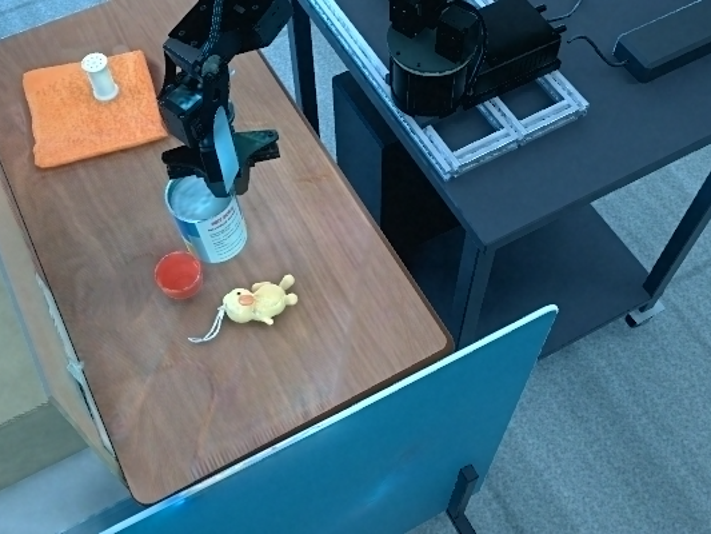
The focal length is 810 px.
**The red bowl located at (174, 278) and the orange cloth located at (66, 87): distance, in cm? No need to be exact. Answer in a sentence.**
A string stretched from the red bowl located at (174, 278) to the orange cloth located at (66, 87) would measure 31 cm.

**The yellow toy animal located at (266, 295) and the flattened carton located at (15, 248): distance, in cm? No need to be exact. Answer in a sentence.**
A string stretched from the yellow toy animal located at (266, 295) to the flattened carton located at (15, 248) would measure 24 cm.

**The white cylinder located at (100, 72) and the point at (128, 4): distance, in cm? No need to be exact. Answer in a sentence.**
A string stretched from the white cylinder located at (100, 72) to the point at (128, 4) would measure 17 cm.

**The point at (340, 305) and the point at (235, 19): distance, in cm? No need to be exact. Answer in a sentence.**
A string stretched from the point at (340, 305) to the point at (235, 19) would measure 33 cm.

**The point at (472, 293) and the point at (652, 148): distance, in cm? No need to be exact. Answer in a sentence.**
A string stretched from the point at (472, 293) to the point at (652, 148) would measure 27 cm.

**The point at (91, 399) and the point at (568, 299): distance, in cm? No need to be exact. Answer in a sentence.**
A string stretched from the point at (91, 399) to the point at (568, 299) would measure 92 cm.

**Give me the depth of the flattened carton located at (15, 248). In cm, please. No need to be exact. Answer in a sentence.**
The estimated depth of the flattened carton located at (15, 248) from the camera is 75 cm.

